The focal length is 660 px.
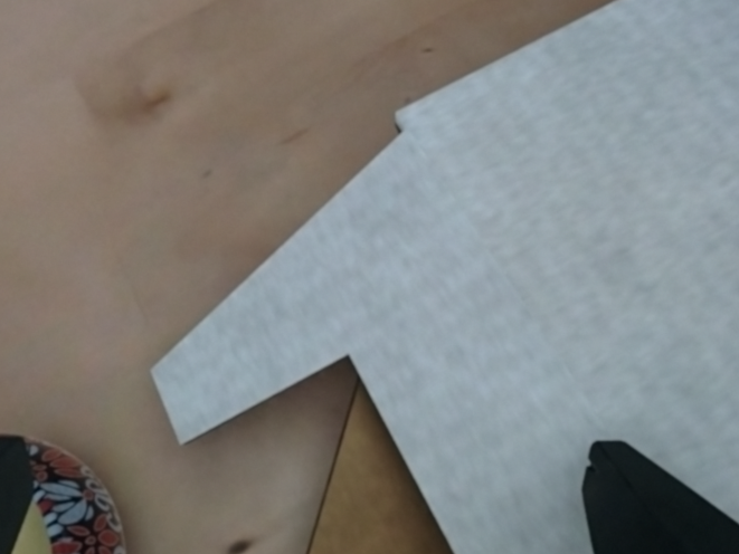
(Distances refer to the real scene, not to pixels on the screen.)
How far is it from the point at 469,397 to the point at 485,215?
0.034 m

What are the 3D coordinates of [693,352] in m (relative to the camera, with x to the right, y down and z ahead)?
(0.056, 0.013, 0.117)

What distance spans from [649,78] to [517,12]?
3.25 inches

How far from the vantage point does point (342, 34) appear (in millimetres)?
205

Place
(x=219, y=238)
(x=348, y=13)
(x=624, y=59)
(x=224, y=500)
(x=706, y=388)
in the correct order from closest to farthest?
(x=706, y=388) < (x=624, y=59) < (x=224, y=500) < (x=219, y=238) < (x=348, y=13)

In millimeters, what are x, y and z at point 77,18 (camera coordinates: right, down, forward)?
(-98, -87, 213)

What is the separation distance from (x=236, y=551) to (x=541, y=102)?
4.91 inches

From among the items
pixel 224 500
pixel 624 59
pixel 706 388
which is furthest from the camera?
pixel 224 500

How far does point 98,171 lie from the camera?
195 millimetres

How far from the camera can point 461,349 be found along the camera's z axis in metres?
0.123

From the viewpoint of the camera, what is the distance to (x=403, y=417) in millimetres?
123

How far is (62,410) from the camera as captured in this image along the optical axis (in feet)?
0.569

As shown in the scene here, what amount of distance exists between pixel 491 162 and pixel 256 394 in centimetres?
6.6

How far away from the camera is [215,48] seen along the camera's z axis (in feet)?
0.676

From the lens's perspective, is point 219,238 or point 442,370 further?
point 219,238

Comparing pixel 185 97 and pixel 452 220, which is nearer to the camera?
pixel 452 220

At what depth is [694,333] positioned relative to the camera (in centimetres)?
11.8

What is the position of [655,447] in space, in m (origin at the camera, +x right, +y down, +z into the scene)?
(0.047, 0.028, 0.113)

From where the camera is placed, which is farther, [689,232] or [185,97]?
[185,97]

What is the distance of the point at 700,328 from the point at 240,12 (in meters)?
0.166

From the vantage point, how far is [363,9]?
0.207 m

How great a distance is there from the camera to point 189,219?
188 millimetres

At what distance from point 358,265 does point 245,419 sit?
0.063 meters
